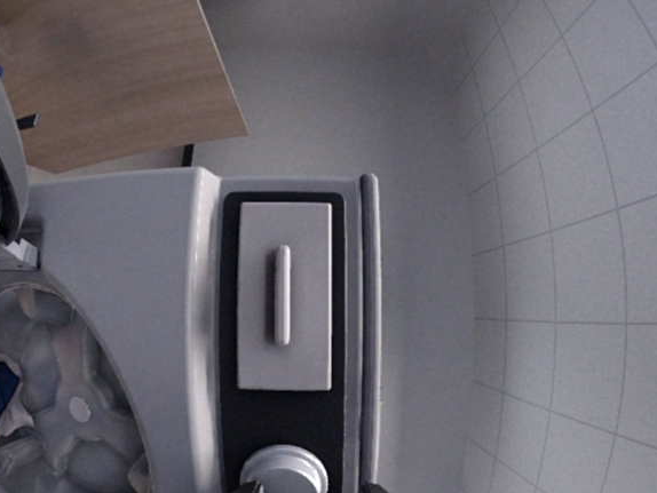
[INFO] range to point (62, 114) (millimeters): 725
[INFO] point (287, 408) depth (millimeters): 165
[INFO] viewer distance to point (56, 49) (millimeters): 460
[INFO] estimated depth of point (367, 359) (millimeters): 175
